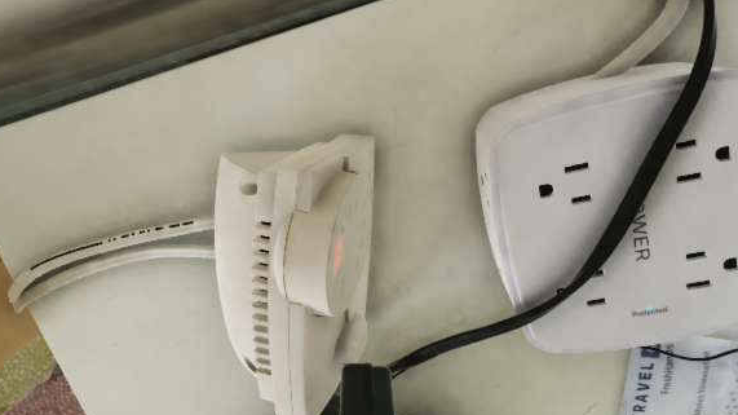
(1) How far do you reckon the white electric blanket control located at 295,238 is from the point at 63,242?
Solution: 6.5 in.
(2) Give me the difference in range between the point at 578,376 and the point at 606,287, the first being farther.
Solution: 2.6 in.
(3) How far does the point at 27,197 sit from the black power cable located at 668,129?
Solution: 11.4 in.
(4) Can you tell how far the black power cable located at 668,129 is from the camera?
Solution: 6.4 in.
(5) checking depth order, the point at 337,402 or the white electric blanket control located at 295,238 nearer the camera?
Solution: The white electric blanket control located at 295,238.
